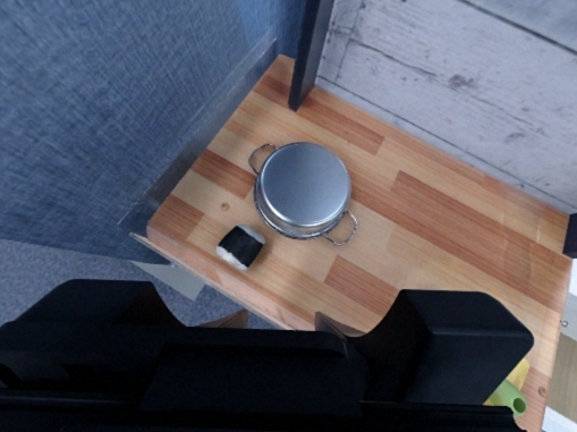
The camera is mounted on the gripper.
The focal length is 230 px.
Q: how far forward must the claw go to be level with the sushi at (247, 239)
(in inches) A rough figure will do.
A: About 2 inches
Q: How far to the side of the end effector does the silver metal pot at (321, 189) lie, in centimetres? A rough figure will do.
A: Right: 3 centimetres
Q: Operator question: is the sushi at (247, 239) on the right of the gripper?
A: No
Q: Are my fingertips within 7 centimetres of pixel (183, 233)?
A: No
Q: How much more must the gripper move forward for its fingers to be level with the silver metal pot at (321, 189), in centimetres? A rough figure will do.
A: About 9 centimetres
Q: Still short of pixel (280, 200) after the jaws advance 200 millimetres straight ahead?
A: No
